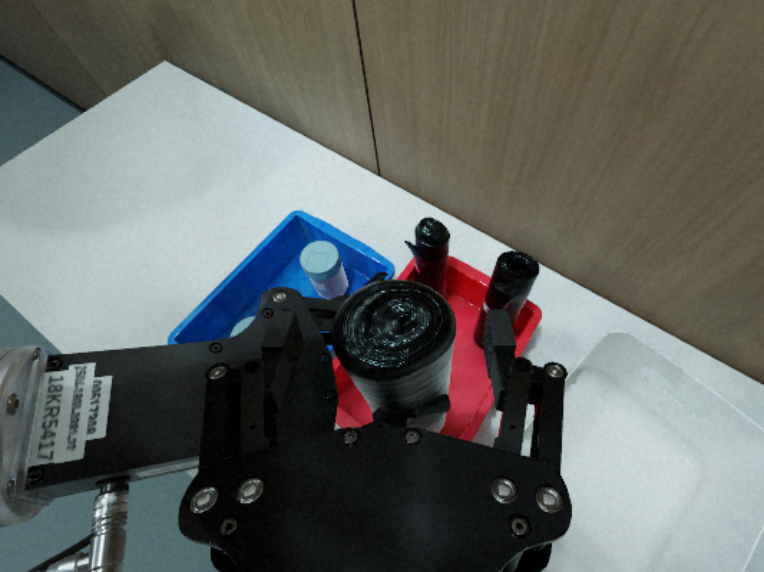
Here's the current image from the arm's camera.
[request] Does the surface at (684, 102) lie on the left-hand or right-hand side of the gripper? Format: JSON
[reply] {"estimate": "right"}
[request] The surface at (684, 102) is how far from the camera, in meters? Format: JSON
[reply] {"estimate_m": 0.326}
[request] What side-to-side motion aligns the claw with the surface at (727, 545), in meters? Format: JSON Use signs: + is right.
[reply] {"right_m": 0.289}
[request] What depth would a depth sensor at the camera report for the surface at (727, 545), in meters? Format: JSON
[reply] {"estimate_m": 0.357}
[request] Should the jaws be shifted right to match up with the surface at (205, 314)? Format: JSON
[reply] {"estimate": false}
